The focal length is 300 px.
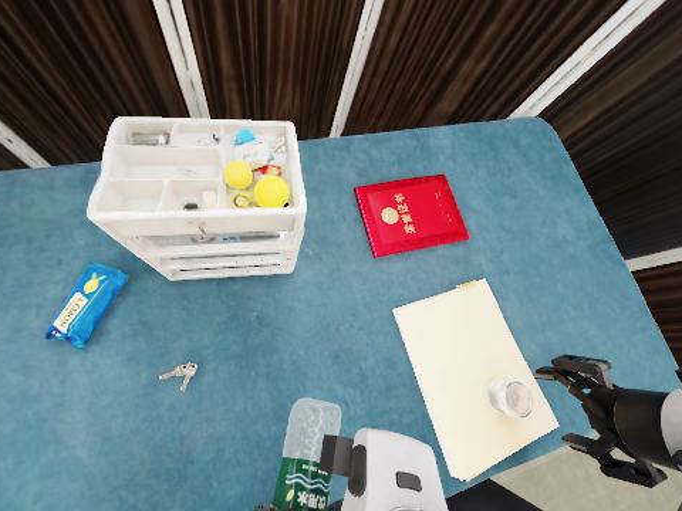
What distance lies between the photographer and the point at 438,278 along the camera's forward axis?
23.97 inches

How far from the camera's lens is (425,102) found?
3.088 feet

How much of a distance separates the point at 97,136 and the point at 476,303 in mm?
1060

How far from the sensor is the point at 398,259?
0.601 m

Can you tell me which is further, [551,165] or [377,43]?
[377,43]

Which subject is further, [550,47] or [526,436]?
[550,47]

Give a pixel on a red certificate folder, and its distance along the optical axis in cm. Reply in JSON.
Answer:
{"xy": [394, 215], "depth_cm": 61.5}

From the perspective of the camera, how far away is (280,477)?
0.327 metres

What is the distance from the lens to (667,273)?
36.24 inches

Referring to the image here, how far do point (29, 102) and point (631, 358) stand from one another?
1.468 metres

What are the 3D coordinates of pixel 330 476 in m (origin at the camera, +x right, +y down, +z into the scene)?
(-0.014, 0.252, 0.338)

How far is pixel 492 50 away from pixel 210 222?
82.0cm

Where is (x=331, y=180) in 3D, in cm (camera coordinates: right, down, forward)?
(-2.4, -15.6, 61.9)

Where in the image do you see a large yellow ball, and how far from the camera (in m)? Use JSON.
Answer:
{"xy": [273, 198], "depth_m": 0.338}

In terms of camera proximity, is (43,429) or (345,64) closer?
(43,429)

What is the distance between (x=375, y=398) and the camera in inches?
20.20

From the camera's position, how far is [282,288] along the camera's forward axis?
529 mm

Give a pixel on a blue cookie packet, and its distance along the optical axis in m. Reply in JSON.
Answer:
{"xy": [87, 298], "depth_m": 0.427}

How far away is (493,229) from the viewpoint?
0.677 m

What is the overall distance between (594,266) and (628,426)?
0.476 m
